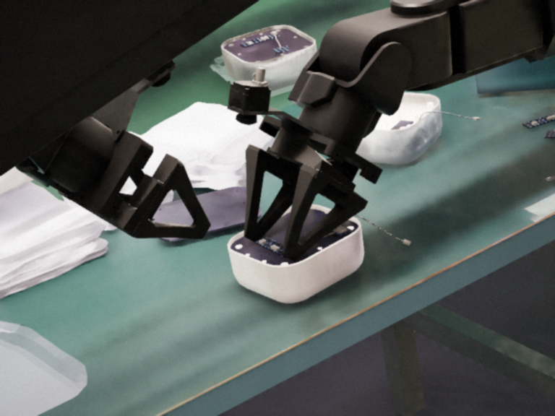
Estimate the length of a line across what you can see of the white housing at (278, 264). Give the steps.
Physical span ≈ 11.3 cm
Opposite edges: (232, 271), (364, 254)
Span in pixels = √((364 - 232)² + (271 - 254)²) = 133 px
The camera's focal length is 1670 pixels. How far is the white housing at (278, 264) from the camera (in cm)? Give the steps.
Depth = focal length × physical span / span in pixels = 1670 × 11.3 / 133 = 141.9 cm
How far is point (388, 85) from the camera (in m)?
1.394
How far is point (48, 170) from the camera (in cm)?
125.2
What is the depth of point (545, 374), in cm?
232.6
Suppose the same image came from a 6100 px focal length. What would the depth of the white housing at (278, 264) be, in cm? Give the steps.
Depth = focal length × physical span / span in pixels = 6100 × 11.3 / 133 = 518.3 cm
